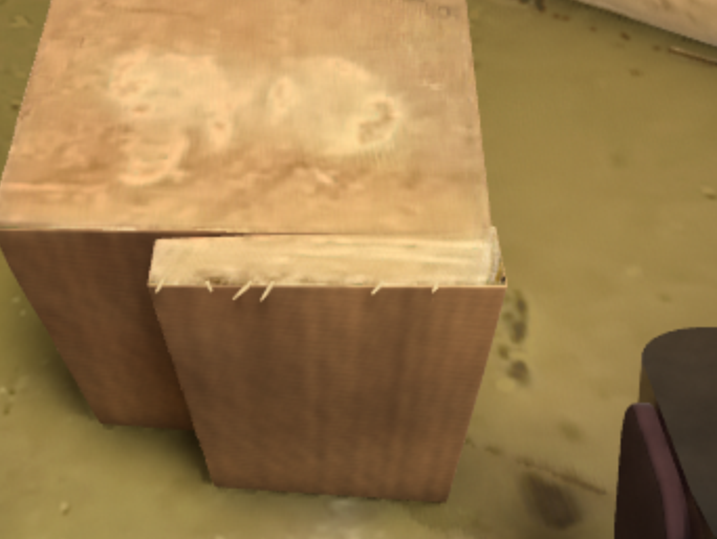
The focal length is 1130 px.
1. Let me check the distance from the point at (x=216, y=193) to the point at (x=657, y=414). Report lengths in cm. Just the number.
7.1
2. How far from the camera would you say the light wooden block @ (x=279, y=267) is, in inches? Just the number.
6.3
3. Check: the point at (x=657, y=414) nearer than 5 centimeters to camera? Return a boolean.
false
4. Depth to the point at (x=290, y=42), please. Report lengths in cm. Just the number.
18.8
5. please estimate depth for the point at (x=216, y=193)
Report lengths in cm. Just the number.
16.8
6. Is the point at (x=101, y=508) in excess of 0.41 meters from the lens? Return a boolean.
false
